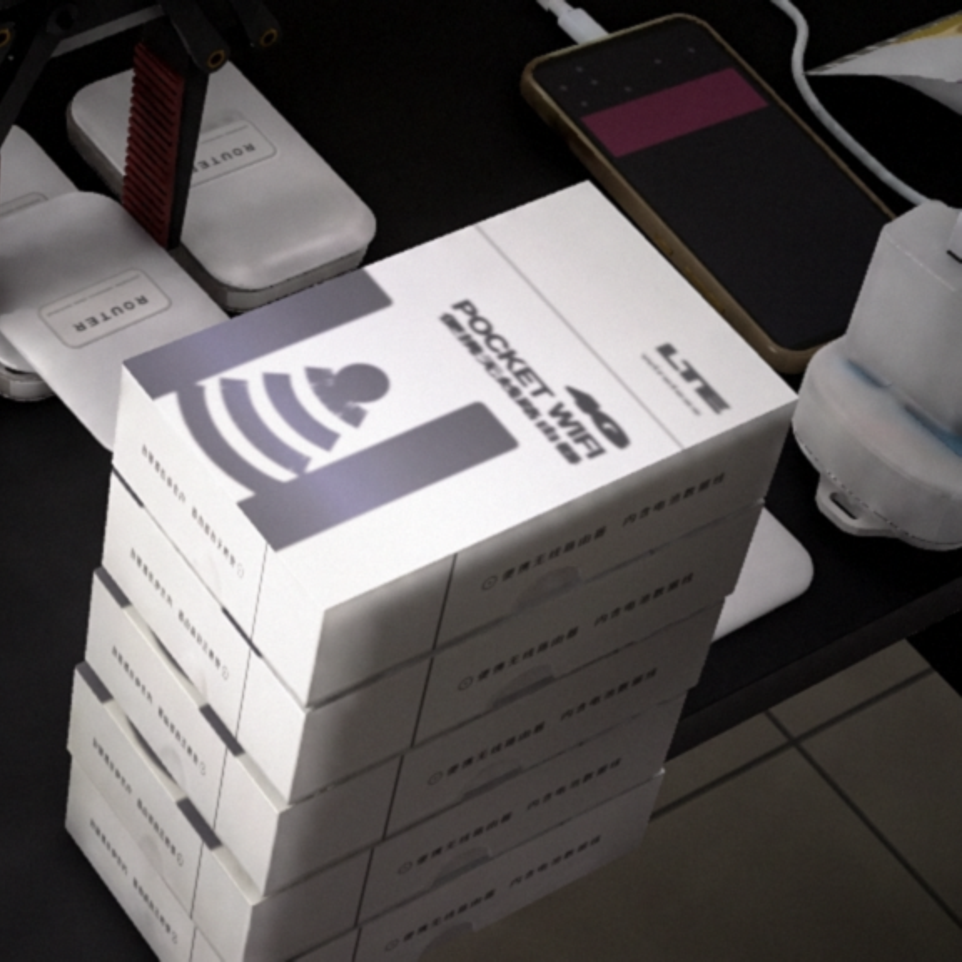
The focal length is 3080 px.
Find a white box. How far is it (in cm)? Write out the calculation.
Location: (341, 421)
Edge pixels: (180, 550), (711, 305)
Size in the image = sqrt((711 - 180)^2 + (550 - 305)^2) = 585 px
Real size: about 14.6 cm
Depth = focal length * real size / size in the image = 3080 * 14.6 / 585 = 76.9 cm
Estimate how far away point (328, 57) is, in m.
1.094
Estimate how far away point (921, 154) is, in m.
1.097
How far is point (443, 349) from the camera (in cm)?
74.0
